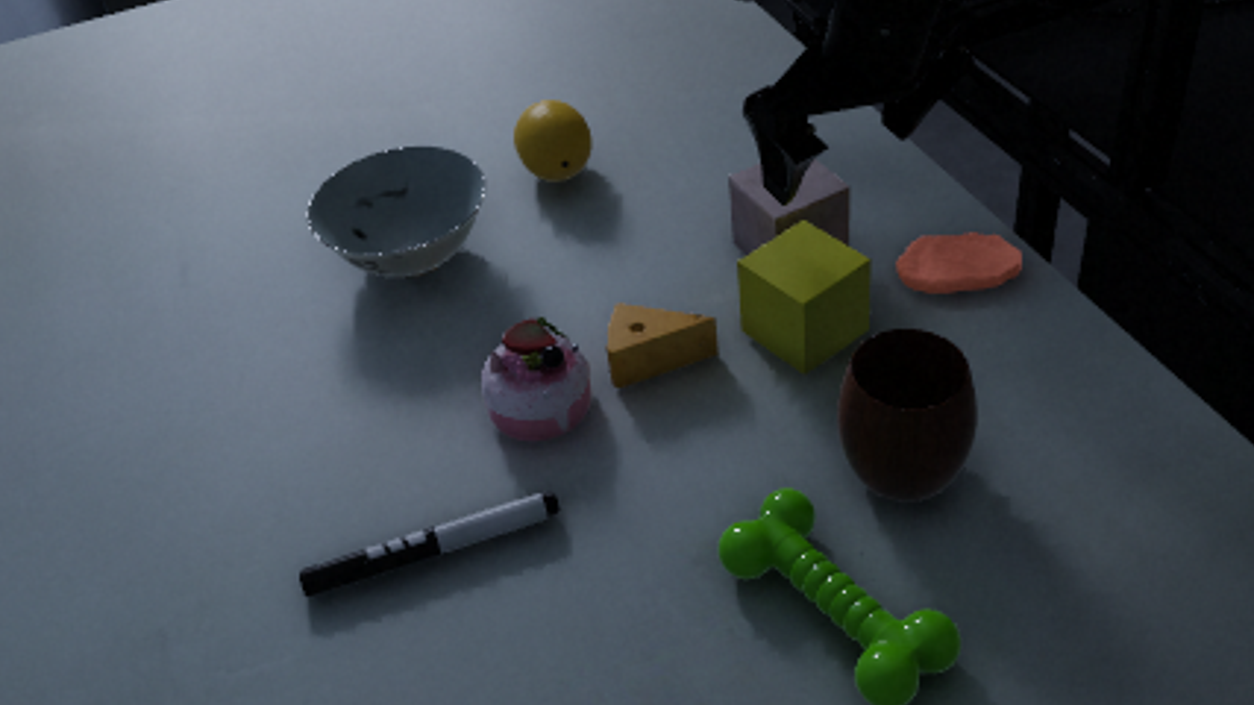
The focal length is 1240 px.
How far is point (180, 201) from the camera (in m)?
1.00
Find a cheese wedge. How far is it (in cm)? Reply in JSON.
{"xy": [641, 351], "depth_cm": 77.7}
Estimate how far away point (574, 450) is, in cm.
75.5
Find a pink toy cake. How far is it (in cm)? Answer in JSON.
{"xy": [521, 383], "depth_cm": 75.1}
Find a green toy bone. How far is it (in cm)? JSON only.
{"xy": [935, 635], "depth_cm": 60.0}
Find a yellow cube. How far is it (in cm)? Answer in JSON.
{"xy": [800, 298], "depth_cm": 74.9}
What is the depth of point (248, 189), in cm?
100.8
